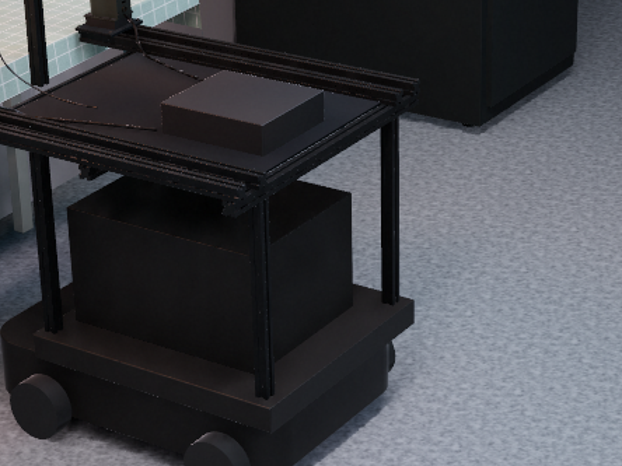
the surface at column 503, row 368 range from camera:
4.72 meters.
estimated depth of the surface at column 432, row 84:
6.07 meters.
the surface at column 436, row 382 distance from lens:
4.66 meters.
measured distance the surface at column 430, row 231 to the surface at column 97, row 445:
1.37 meters.
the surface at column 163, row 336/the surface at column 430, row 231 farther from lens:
The surface at column 430, row 231.
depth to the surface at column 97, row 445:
4.43 meters.
